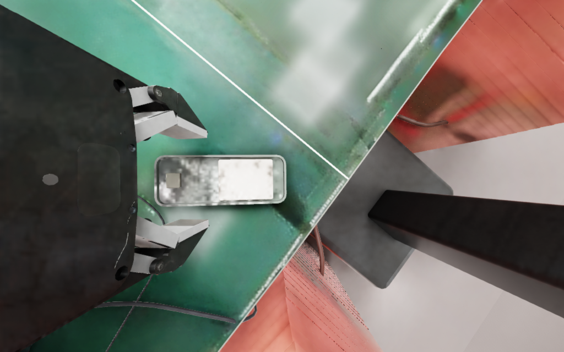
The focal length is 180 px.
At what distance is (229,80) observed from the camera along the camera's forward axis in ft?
0.590

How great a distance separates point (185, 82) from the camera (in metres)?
0.176

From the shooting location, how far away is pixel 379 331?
980mm

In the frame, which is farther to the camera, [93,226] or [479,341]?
[479,341]

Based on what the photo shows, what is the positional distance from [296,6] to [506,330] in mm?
1943

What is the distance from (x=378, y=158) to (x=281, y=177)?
721mm

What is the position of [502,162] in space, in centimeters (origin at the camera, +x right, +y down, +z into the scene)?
(134.2, -8.2, 107.2)

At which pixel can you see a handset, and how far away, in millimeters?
(185, 181), 165 millimeters

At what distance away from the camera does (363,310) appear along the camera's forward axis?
38.31 inches

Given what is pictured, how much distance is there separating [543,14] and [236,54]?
2.124 feet

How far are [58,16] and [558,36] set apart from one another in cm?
83.2

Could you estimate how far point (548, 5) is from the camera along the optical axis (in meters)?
0.352

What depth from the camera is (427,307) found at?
101.1 centimetres

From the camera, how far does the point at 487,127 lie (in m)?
0.618

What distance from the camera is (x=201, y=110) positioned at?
177mm

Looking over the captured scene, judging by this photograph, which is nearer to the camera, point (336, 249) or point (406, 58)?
point (406, 58)

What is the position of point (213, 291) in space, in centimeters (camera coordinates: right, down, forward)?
(-6.8, 11.6, 17.6)

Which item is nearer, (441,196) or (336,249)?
(441,196)
